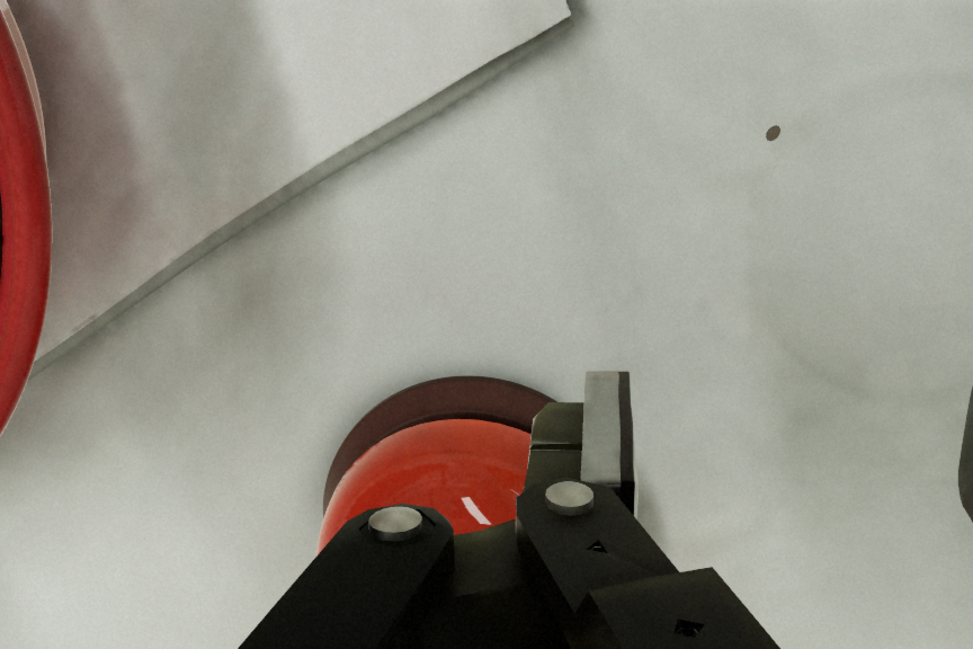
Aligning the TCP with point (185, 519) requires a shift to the left.
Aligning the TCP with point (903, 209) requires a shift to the right.
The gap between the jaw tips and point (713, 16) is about 9.1 cm.
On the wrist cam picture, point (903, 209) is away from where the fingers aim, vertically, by 1.6 cm up.
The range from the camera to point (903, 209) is 22.8 cm.
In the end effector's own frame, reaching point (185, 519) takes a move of 12.7 cm left, 6.1 cm down and 7.1 cm forward.
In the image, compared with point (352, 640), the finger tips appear higher.
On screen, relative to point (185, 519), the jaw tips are higher.
